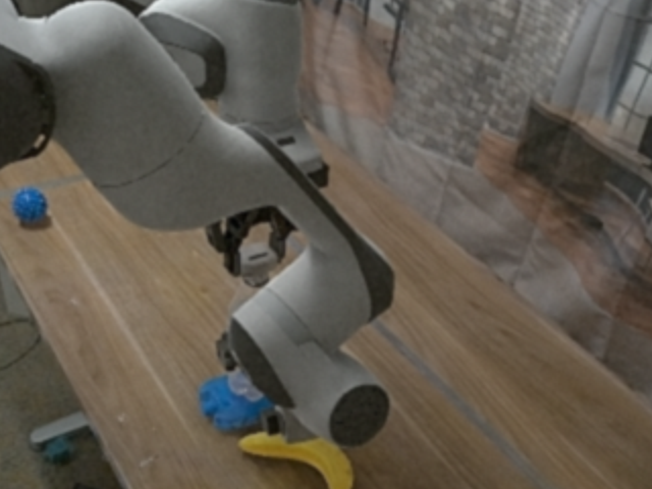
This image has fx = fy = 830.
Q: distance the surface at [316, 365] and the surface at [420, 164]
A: The distance from the surface at [316, 365] to the surface at [420, 164] is 36.6 in.
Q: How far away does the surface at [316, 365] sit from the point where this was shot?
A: The surface at [316, 365] is at a depth of 31.1 in.
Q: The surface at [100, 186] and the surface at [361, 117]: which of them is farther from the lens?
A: Looking at the surface at [100, 186] and the surface at [361, 117], the one further back is the surface at [361, 117].
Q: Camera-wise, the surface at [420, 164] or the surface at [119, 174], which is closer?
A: Looking at the surface at [420, 164] and the surface at [119, 174], what sits nearer the lens is the surface at [119, 174].
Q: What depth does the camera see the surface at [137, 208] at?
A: The z-distance from the camera to the surface at [137, 208] is 25.7 in.
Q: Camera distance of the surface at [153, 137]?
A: Measured from the camera, the surface at [153, 137] is 24.3 in away.
